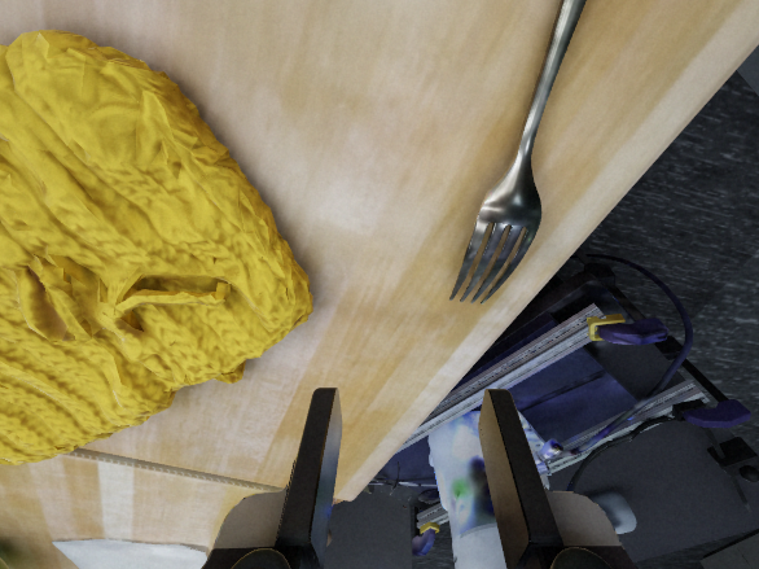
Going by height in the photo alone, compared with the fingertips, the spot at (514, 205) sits higher.
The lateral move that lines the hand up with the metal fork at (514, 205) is 1.7 in to the right.
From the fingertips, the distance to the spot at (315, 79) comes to 4.7 in.
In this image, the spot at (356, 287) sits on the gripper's left.
